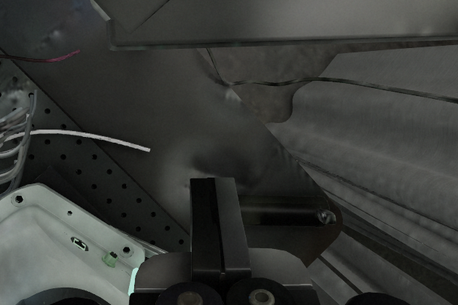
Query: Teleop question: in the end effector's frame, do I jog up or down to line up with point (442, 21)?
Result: Go up.
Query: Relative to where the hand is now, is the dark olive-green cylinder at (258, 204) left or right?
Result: I'm going with right.
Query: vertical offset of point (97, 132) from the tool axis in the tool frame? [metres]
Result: Move the gripper 0.166 metres down.
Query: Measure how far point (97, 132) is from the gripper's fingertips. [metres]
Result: The gap is 0.448 metres.
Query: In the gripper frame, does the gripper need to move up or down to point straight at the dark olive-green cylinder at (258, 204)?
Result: You'd move down.
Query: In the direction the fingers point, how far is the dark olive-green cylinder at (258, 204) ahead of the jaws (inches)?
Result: About 14.4 inches.
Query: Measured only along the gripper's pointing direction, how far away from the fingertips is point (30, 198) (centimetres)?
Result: Roughly 32.0 centimetres ahead of the tips.
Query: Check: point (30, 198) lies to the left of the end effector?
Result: yes
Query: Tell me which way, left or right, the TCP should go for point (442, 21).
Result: For point (442, 21), it's right.
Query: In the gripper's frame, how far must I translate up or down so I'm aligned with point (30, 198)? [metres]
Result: You'd move 0.209 metres down.
